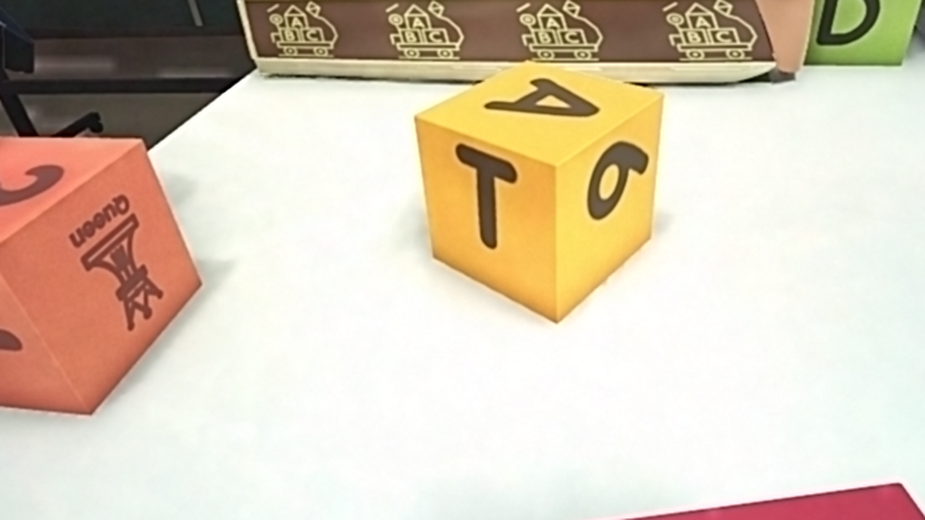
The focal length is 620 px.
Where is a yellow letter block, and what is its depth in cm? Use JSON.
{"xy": [523, 194], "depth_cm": 15.1}
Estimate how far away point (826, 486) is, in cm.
12.2
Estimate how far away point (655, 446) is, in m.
0.132
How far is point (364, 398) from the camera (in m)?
0.148
